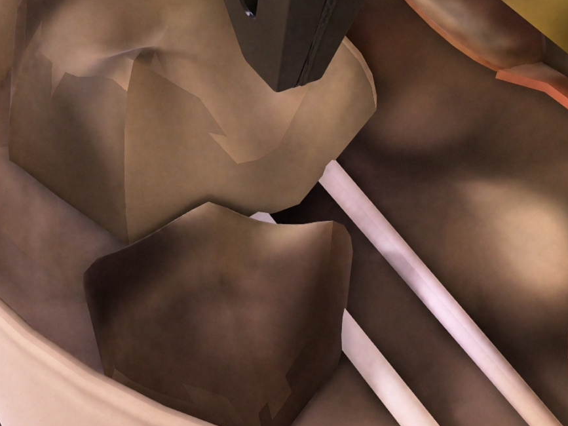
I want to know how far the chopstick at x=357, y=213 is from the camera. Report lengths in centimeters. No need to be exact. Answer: 45 cm.
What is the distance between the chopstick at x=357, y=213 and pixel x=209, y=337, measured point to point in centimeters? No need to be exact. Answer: 5 cm.
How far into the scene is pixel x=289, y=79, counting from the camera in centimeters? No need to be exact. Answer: 42 cm.
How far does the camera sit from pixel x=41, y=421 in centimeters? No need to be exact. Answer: 40 cm.
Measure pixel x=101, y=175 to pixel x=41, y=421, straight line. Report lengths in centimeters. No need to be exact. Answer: 6 cm.
